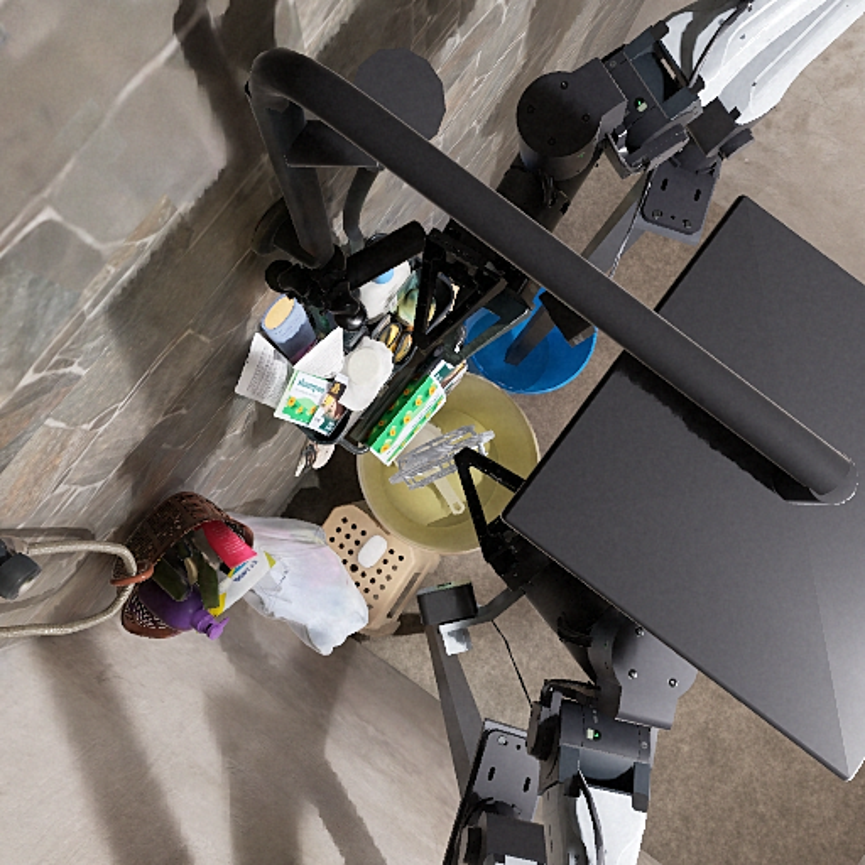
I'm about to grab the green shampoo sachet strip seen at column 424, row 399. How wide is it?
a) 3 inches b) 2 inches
a
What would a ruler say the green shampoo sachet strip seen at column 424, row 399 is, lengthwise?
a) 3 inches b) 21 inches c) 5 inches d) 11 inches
c
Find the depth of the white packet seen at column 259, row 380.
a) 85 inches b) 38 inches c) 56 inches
b
